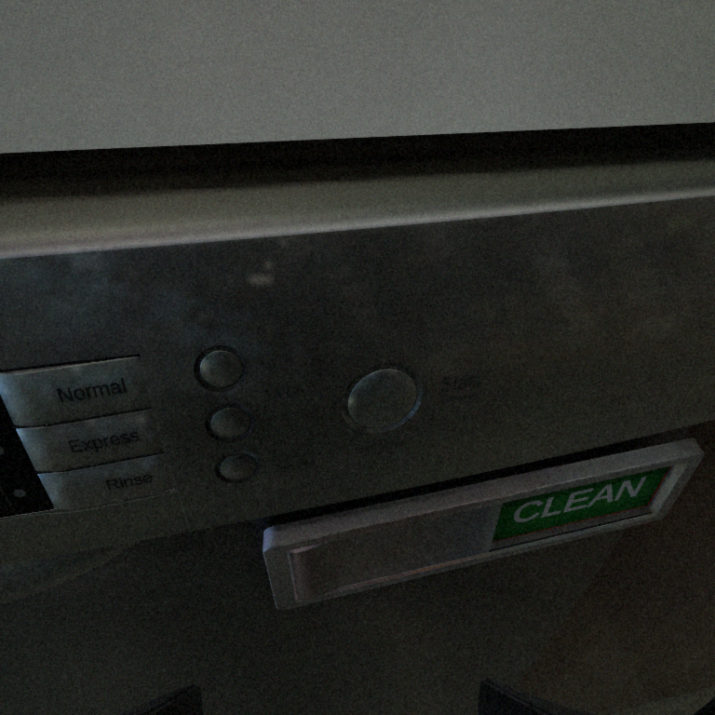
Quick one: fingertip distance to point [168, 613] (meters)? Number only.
0.105
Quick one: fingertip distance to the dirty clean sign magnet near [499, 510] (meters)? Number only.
0.092
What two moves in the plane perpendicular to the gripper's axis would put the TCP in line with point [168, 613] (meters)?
0.071 left and 0.036 down
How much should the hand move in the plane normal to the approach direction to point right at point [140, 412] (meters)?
0.049 left and 0.078 up
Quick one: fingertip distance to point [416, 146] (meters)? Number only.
0.153
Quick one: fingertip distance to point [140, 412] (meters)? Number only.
0.093
